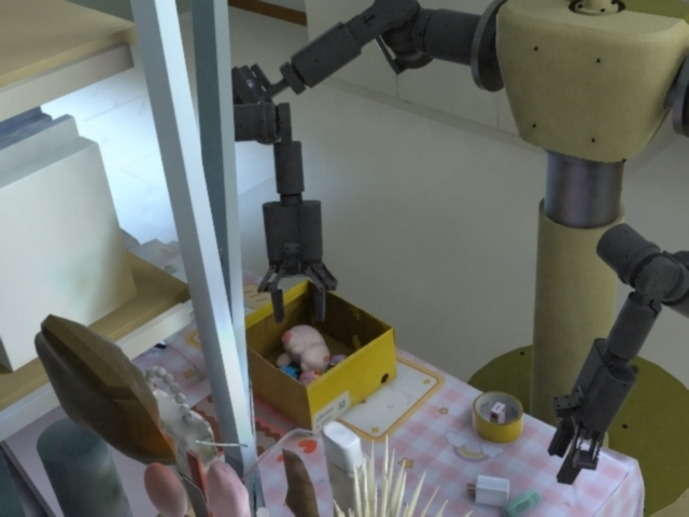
- Distance of the surface at 661,447 from the lens?
- 2.03 m
- Along the viewing direction, how far away is the surface at 560,95?
- 1.53 m
- Find the depth of the pink plush pig @ 303,350.
- 1.73 m
- Out of the mint green block @ 528,501 and the surface at 335,334, which is closer in?
- the mint green block @ 528,501
- Depth of the surface at 41,491 minus depth of the surface at 46,166?
- 0.17 m
